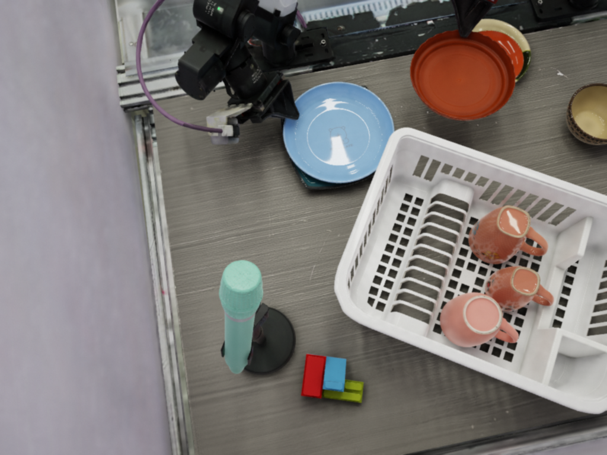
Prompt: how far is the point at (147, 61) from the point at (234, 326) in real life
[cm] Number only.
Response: 67.4

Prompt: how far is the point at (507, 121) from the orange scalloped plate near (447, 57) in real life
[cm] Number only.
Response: 17.8

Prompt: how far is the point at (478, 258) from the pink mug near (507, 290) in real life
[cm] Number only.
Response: 11.6

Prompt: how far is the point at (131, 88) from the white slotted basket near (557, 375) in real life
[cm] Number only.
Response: 91.1

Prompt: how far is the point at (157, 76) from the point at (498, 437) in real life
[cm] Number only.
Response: 89.0

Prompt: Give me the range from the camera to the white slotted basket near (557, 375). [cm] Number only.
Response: 87.5

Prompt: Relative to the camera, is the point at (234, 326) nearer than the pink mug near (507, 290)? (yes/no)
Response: Yes

